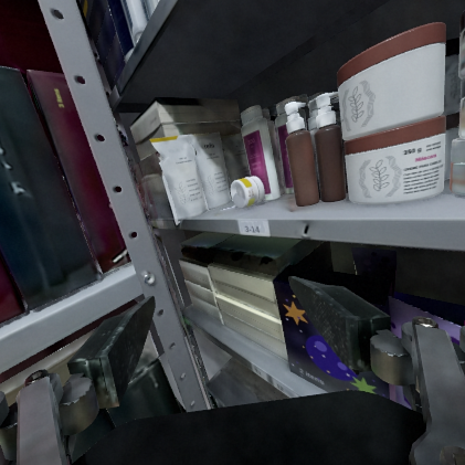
The dark teal box @ (11, 187): how far in front of the fingers, along the direction the hand points?
A. 0.055 metres
B. 0.094 metres
A

Along the hand's up/down axis, how far is the refill pouch @ (187, 190) from the gripper's pointing line?
A. up: 0.084 metres
B. down: 0.084 metres
A

Compute the left/right, up/down and forward/back components of the move to the pump bottle @ (299, 168), in the hand frame.
A. right: 0.131 metres, down: 0.107 metres, forward: 0.188 metres
B. left: 0.131 metres, down: 0.107 metres, forward: 0.188 metres
C. right: 0.131 metres, up: 0.107 metres, forward: 0.188 metres
D. left: 0.131 metres, up: 0.107 metres, forward: 0.188 metres
C

